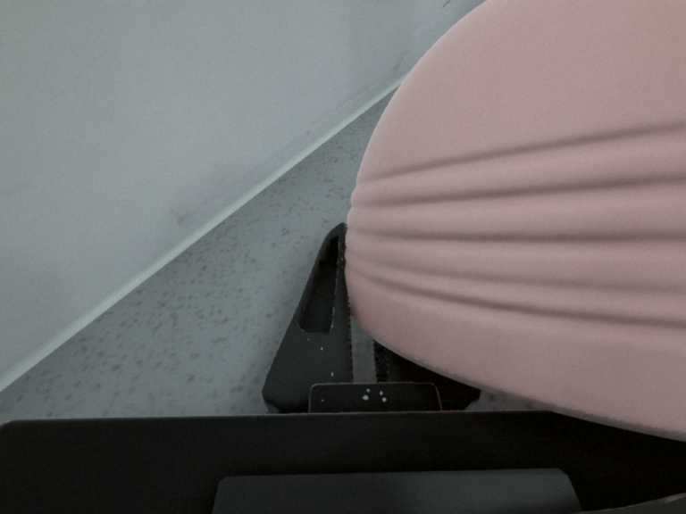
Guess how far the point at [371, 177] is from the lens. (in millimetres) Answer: 78 millimetres.
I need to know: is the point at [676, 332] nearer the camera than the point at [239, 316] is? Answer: Yes.
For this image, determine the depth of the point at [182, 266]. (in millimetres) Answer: 188 millimetres.
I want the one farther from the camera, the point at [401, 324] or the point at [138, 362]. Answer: The point at [138, 362].
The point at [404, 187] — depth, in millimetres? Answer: 63 millimetres.
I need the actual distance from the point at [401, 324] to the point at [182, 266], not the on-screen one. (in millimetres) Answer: 163 millimetres.
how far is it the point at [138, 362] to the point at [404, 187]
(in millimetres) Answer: 150 millimetres.
